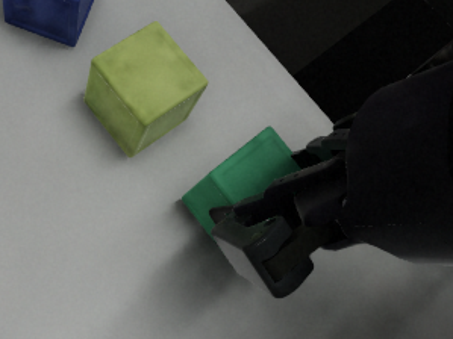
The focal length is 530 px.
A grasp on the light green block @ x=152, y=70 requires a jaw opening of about 0.08 m.
